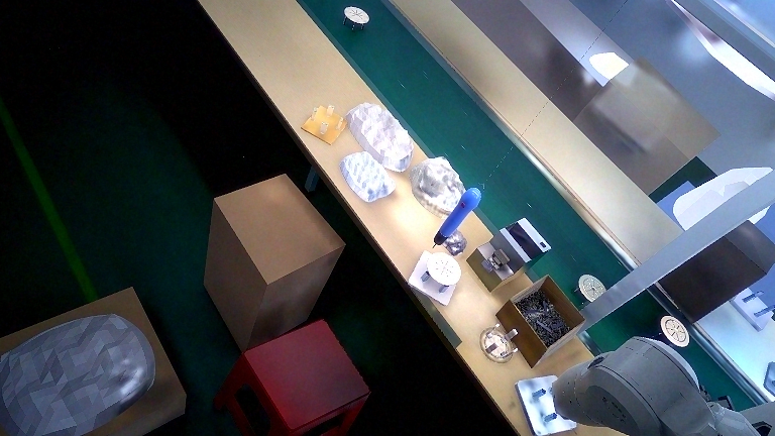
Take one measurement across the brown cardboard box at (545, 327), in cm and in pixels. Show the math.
Physical size ≈ 20.0 cm
Edges: (519, 292), (560, 347)
Size in the image = √((560 − 519)² + (347 − 292)²) = 69 px
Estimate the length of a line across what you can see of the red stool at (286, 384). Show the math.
Physical size ≈ 28.6 cm
Edges: (268, 341), (306, 431)
Size in the image = √((306 − 268)² + (431 − 341)²) = 98 px
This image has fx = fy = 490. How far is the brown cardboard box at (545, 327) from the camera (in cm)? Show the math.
Distance = focal length × physical size / size in the image = 490 × 20.0 / 69 = 142.0 cm
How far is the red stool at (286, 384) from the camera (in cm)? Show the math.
Distance = focal length × physical size / size in the image = 490 × 28.6 / 98 = 143.0 cm
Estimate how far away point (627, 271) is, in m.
1.812
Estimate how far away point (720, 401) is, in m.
1.372
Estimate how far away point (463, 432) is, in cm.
206.3
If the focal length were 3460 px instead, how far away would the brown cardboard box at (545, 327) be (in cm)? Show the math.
Distance = focal length × physical size / size in the image = 3460 × 20.0 / 69 = 1002.9 cm
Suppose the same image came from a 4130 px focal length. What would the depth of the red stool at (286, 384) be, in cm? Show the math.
Distance = focal length × physical size / size in the image = 4130 × 28.6 / 98 = 1205.3 cm
